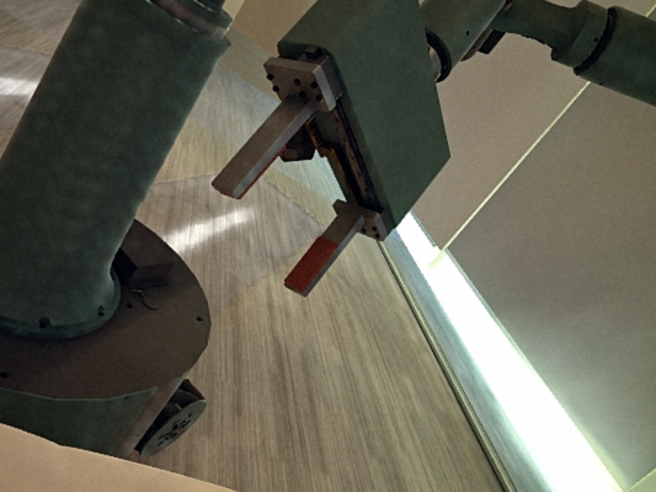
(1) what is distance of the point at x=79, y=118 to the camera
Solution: Roughly 55.3 centimeters.
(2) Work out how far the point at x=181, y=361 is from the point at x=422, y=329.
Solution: Roughly 155.4 centimeters.
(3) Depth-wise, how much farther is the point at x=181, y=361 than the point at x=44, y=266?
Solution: Roughly 13.6 centimeters.
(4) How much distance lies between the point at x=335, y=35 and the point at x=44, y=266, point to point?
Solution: Roughly 51.2 centimeters.
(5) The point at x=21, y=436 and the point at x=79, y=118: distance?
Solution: Roughly 32.5 centimeters.
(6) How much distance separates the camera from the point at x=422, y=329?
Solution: Roughly 217.7 centimeters.
